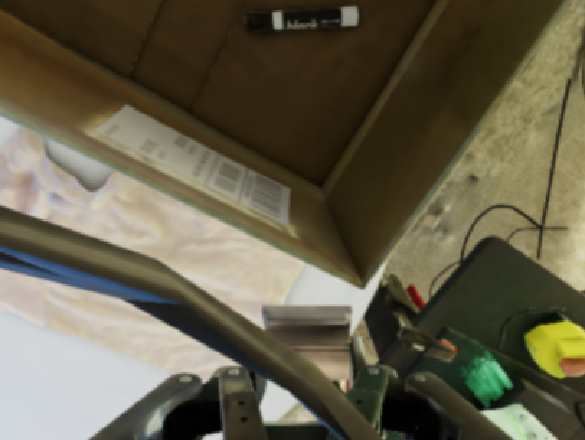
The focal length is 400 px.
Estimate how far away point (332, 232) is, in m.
0.356
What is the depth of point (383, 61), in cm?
45.8
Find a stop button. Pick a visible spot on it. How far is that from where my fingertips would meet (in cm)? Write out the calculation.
Where the fingertips would meet: pixel (307, 353), depth ≈ 20.8 cm
Stop button: pixel (562, 336), depth ≈ 58.8 cm
Forward = object depth - fingertip depth = 58.8 - 20.8 = 38.0 cm
Right of the fingertips ≈ 36.8 cm
Down from the fingertips ≈ 8.1 cm
Total distance = √(forward² + right² + down²) = √(38.0² + 36.8² + 8.1²) = 53.5 cm
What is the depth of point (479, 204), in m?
1.367
